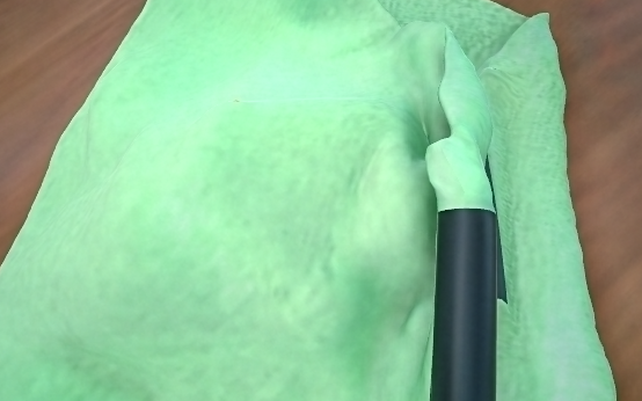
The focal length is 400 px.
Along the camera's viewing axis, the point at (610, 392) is 75 mm out.
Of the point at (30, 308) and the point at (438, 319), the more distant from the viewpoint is the point at (30, 308).
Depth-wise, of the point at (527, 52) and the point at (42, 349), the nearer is the point at (42, 349).
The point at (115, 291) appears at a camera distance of 76 mm.
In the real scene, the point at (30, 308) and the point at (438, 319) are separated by 88 mm, point to point.
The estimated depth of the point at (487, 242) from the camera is 63 mm.
